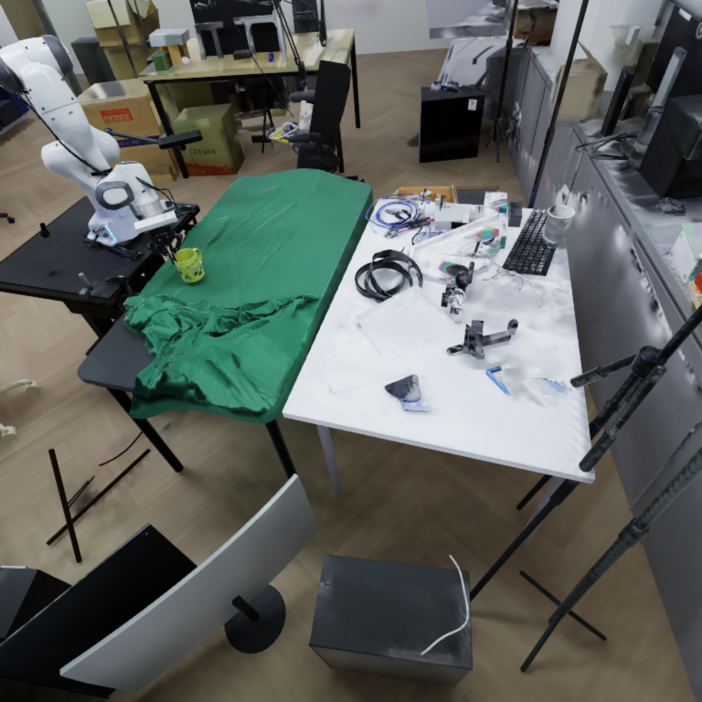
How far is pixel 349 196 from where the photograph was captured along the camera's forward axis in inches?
79.03

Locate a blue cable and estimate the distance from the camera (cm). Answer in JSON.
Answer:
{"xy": [391, 203], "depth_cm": 197.6}

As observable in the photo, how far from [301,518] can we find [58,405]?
1634mm

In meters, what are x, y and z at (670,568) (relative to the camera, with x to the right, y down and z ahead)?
(1.054, 0.716, 1.463)

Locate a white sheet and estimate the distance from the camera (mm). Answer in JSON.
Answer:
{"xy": [389, 329], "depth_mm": 1446}

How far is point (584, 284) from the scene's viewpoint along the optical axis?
215.2cm

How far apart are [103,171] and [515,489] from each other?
191.8 centimetres

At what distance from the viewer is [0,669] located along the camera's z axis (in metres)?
1.073

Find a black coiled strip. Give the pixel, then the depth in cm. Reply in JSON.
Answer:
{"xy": [381, 294], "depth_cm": 153.1}

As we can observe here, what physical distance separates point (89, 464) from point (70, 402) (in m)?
0.438

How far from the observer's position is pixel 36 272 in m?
1.763

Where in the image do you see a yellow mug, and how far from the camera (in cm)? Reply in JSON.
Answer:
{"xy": [188, 270], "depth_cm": 162.1}

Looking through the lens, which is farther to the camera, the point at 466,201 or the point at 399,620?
the point at 466,201

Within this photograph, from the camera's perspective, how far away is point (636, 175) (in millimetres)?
1862

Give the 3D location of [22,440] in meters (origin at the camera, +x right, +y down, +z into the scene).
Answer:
(-1.612, 0.437, 2.174)

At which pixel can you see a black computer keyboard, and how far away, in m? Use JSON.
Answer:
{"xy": [538, 257], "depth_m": 1.619}

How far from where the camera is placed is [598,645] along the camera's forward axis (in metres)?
1.444

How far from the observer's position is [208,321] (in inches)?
57.49

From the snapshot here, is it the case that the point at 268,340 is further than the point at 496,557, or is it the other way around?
the point at 496,557

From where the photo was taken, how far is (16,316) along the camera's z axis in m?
2.807

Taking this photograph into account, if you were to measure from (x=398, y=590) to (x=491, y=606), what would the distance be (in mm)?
585

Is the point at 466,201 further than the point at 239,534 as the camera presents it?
Yes
